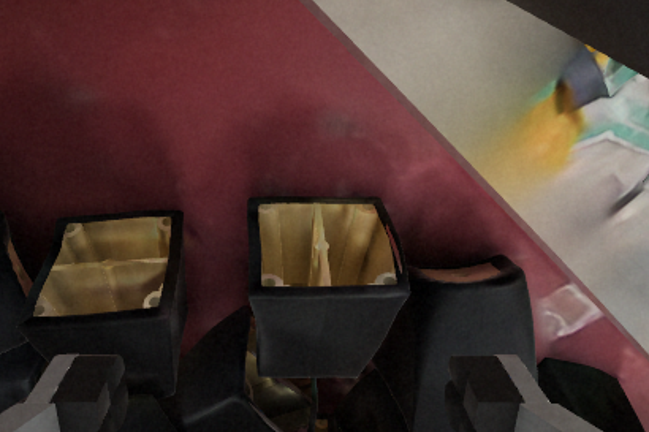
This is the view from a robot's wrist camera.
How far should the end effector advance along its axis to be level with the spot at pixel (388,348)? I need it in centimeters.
About 11.4 cm along the axis.
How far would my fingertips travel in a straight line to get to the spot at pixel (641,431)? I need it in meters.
The gap is 0.246 m.
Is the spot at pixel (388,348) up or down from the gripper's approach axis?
In the tool frame, pointing straight at the spot at pixel (388,348) requires the gripper to move down.
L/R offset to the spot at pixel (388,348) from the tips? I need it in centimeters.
Close to 5.3 cm to the right.
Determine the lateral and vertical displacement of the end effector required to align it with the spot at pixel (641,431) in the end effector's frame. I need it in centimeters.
Go 18.5 cm to the right and 12.4 cm down.
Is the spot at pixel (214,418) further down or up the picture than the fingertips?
In the picture, the spot at pixel (214,418) appears further down.
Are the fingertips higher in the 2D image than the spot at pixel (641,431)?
Yes.
